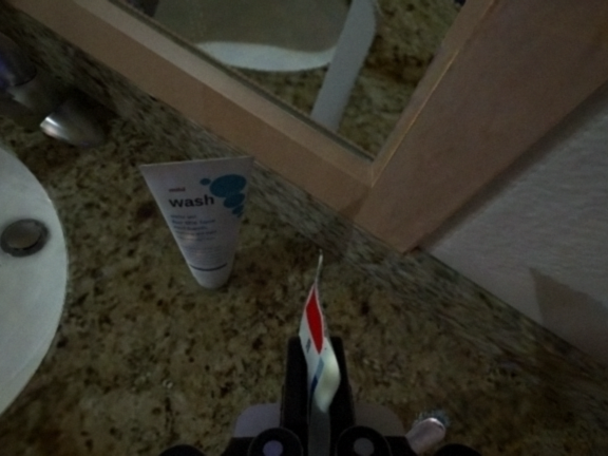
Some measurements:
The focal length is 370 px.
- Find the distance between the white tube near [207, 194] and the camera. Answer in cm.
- 22.6 cm
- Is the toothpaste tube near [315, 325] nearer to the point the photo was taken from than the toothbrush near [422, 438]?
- Yes
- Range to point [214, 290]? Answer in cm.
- 36.4 cm
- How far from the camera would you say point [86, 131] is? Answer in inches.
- 15.8 in
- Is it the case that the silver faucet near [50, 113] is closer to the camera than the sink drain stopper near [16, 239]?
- Yes
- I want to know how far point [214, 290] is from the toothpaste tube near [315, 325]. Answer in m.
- 0.276 m
